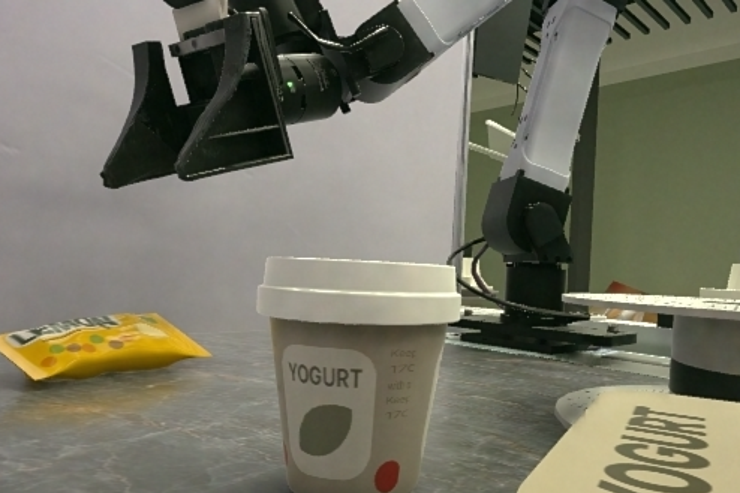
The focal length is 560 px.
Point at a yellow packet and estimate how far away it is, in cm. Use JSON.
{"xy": [153, 340], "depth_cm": 37.5}
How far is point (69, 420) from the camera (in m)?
0.25
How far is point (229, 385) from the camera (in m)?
0.34
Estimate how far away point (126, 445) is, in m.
0.22
